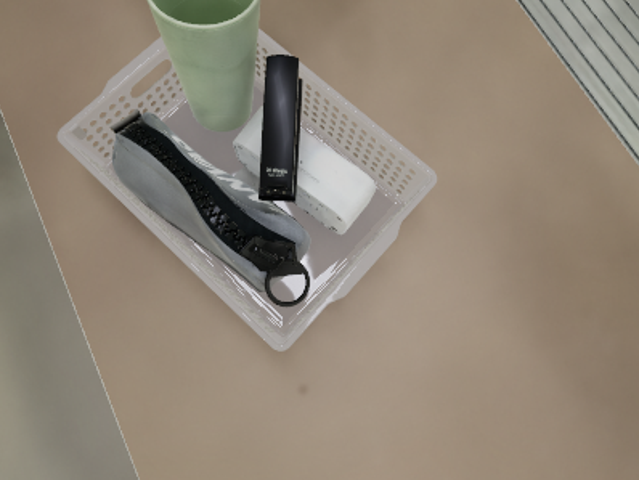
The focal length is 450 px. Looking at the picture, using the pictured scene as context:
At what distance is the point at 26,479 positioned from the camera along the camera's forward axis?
1.195 m

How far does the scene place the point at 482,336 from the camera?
17.90 inches

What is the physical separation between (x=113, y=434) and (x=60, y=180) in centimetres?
100.6

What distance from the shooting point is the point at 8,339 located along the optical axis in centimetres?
127.6

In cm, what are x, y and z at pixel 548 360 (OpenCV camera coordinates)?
(22.4, 11.8, 45.2)

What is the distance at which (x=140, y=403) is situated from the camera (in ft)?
1.394

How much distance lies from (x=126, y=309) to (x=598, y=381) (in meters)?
0.467

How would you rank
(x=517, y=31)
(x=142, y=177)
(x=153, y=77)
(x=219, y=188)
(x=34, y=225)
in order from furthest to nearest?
(x=34, y=225) > (x=517, y=31) > (x=153, y=77) > (x=142, y=177) > (x=219, y=188)

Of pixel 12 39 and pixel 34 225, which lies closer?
pixel 12 39

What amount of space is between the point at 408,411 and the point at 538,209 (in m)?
0.252

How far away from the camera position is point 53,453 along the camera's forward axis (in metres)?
1.213

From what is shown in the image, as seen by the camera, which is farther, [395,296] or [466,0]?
[466,0]

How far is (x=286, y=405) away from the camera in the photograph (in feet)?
1.414

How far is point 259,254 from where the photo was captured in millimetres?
363

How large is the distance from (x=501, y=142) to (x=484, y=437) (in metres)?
0.307

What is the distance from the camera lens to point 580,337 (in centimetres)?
45.9

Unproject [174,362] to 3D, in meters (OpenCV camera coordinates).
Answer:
(-0.141, 0.118, 0.435)

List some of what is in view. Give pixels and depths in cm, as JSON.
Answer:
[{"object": "black stapler", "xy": [281, 170], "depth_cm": 36.9}, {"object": "green cup", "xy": [217, 47], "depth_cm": 34.2}, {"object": "gray pouch", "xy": [179, 172], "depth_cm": 37.4}, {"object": "white box", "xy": [333, 195], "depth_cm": 40.5}]
